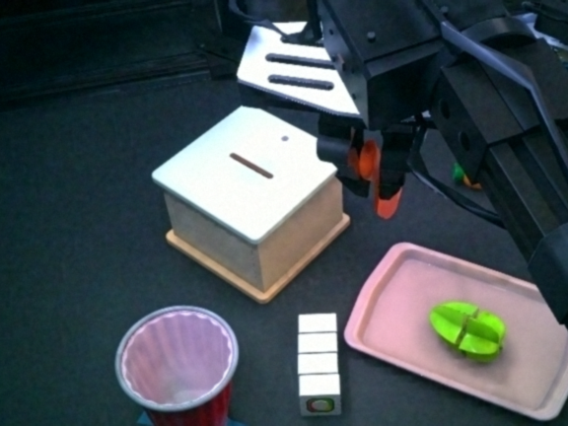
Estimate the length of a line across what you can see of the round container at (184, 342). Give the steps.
True span ≈ 10.2 cm
Edge pixels: (114, 365), (236, 365)
Span in pixels = 236 − 114 = 122 px
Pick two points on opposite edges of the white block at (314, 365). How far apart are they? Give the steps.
True span ≈ 3.7 cm
Edge pixels: (297, 366), (337, 364)
Span in pixels = √((337 − 297)² + (366 − 364)²) = 40 px
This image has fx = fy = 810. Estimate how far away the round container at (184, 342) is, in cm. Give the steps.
Distance from the camera = focal length × true span / span in pixels = 810 × 10.2 / 122 = 67.7 cm
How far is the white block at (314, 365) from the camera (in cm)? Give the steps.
Distance from the camera = focal length × true span / span in pixels = 810 × 3.7 / 40 = 74.9 cm
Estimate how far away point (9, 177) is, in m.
0.997
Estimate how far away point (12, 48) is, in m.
1.187
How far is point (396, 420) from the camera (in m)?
0.752
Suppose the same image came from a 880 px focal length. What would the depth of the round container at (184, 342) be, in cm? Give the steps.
Distance from the camera = focal length × true span / span in pixels = 880 × 10.2 / 122 = 73.6 cm
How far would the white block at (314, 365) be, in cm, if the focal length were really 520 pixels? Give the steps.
Distance from the camera = focal length × true span / span in pixels = 520 × 3.7 / 40 = 48.1 cm
